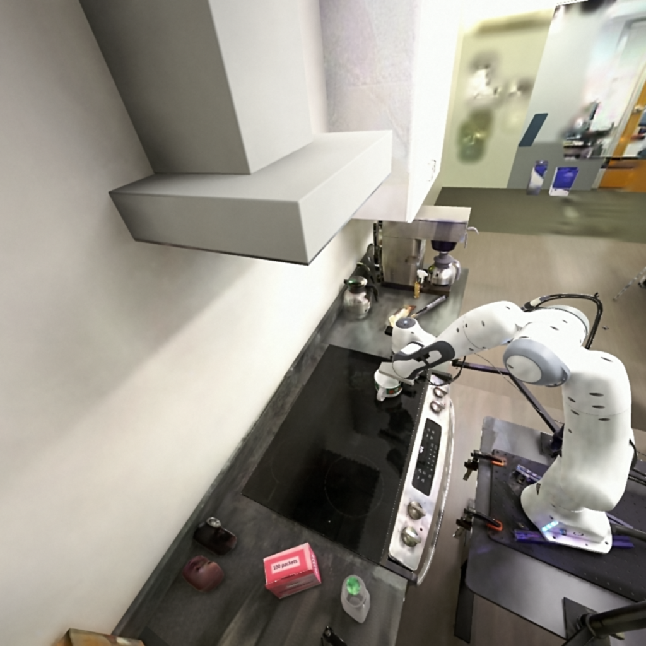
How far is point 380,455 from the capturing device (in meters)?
1.128

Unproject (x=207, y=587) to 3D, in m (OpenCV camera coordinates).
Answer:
(-0.328, 0.753, 0.859)

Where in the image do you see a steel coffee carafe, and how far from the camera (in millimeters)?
[362, 301], 1718 millimeters

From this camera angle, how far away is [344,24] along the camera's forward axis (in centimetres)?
106.8

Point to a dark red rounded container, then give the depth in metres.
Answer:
(197, 568), 0.870 metres

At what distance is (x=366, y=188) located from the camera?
64.2 centimetres

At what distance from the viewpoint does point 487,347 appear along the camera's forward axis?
0.762 meters

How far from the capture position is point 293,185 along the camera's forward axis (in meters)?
0.466

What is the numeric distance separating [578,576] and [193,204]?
132.9 centimetres

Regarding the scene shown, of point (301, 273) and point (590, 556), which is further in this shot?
point (301, 273)

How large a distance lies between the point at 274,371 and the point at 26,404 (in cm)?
81.6

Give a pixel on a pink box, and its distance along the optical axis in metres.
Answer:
(301,569), 0.781 metres

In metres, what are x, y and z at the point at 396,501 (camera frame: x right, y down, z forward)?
(0.245, 0.595, 1.004)

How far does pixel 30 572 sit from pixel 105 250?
0.629 meters

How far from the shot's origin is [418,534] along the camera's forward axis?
0.956 m

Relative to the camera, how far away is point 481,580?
862 millimetres

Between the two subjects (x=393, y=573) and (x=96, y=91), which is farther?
(x=393, y=573)

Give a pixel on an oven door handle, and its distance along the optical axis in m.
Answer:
(452,419), 1.357 m

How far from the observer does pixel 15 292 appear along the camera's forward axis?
0.476 meters

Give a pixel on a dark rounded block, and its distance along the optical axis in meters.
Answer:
(216, 540), 0.934 meters

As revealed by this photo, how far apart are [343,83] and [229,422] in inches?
53.32
